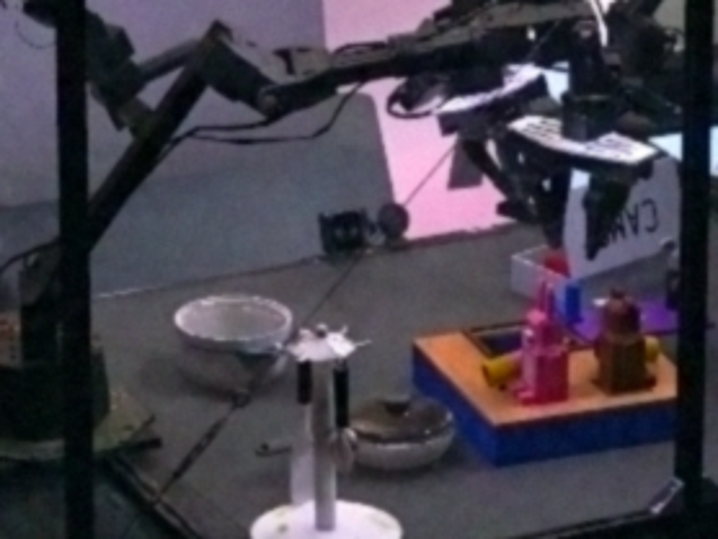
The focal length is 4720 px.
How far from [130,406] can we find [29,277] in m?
0.162

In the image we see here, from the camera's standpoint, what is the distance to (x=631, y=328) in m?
4.500

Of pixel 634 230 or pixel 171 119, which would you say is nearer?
pixel 171 119

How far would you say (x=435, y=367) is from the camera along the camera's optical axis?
15.052ft

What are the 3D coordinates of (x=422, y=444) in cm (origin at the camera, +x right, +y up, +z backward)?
(6.1, -16.8, -451.0)

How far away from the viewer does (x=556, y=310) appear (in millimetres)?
4538

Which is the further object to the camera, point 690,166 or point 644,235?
point 644,235

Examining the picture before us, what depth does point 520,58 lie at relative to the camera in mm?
4405

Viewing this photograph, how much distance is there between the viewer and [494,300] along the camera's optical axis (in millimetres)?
4859

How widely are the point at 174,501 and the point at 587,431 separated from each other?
40.4 centimetres

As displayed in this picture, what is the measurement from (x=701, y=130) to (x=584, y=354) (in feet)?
1.501

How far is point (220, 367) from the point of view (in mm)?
4626

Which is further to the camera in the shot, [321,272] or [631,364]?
[321,272]

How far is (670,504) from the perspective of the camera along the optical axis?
432.0cm

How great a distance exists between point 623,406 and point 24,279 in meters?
0.582

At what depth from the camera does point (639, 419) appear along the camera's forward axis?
450.4cm

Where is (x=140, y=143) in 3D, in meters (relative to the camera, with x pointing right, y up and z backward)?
(-0.204, 0.118, -4.403)
